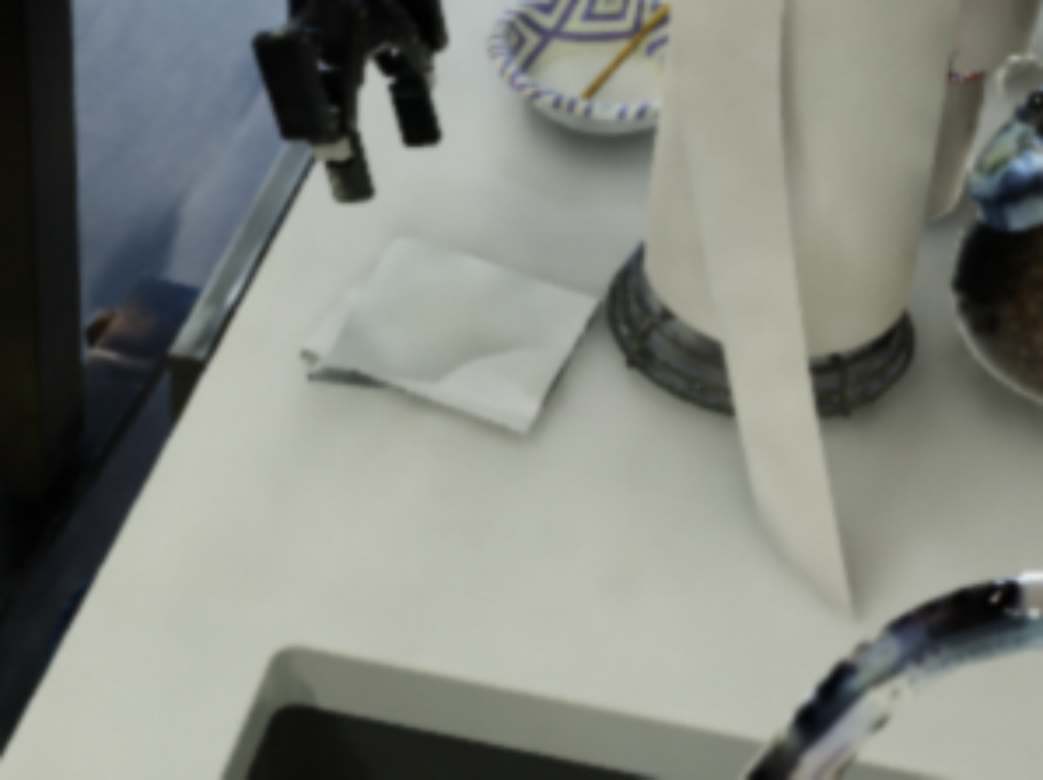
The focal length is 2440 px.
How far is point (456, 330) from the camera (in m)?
1.333
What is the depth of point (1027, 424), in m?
1.320
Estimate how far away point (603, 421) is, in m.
1.295
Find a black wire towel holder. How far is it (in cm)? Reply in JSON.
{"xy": [642, 334], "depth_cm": 132.3}
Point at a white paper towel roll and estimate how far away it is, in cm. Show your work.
Pixel: (834, 166)
Opposite edges: (654, 153), (927, 199)
Apparent size = sqrt((927 - 654)^2 + (199 - 153)^2) = 277 px
Real size ≈ 14.4 cm
Depth = focal length * real size / apparent size = 2440 * 14.4 / 277 = 126.8 cm
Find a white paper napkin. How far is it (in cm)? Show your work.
Pixel: (435, 337)
Opposite edges: (339, 303), (570, 360)
Apparent size = sqrt((570 - 339)^2 + (360 - 303)^2) = 238 px
Real size ≈ 13.2 cm
Depth = focal length * real size / apparent size = 2440 * 13.2 / 238 = 135.3 cm
